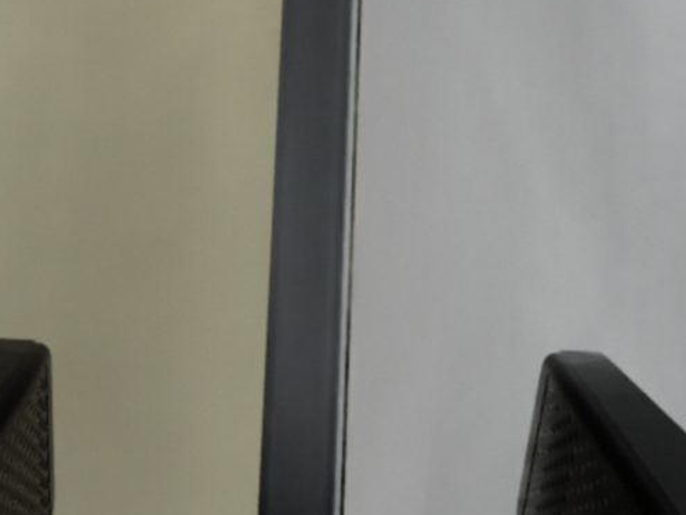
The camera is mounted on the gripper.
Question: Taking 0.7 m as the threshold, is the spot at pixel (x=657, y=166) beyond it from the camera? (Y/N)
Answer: N

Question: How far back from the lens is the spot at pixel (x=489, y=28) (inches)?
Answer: Estimated at 13.5 in.

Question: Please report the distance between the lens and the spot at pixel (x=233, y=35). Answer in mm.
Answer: Looks like 338 mm.

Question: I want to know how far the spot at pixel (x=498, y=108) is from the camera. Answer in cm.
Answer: The spot at pixel (x=498, y=108) sits about 33.8 cm away.

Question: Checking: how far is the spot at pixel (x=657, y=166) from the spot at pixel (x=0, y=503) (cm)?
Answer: Roughly 26.3 cm in a straight line.

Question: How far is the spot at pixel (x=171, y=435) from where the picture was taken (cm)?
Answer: 31.9 cm, roughly.

